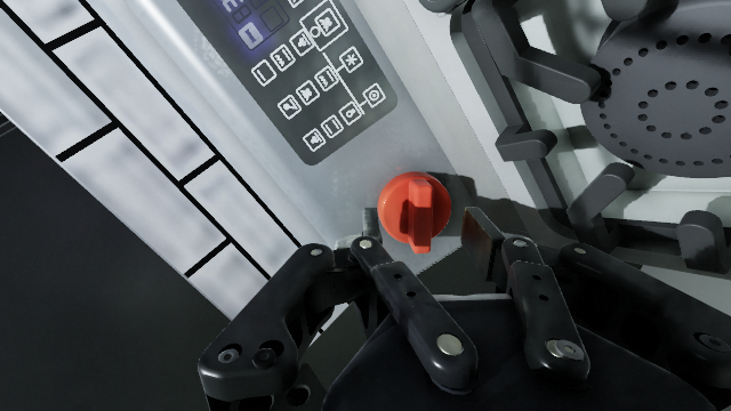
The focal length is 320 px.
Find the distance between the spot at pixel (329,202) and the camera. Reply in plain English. In camera coordinates, the spot at pixel (329,202) has a depth of 18.7 cm.
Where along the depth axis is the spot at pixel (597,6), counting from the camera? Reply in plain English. From where the picture was taken, the spot at pixel (597,6) is about 11.6 cm away.
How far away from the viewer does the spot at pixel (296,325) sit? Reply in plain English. Measured from the camera, the spot at pixel (296,325) is 10.0 cm away.
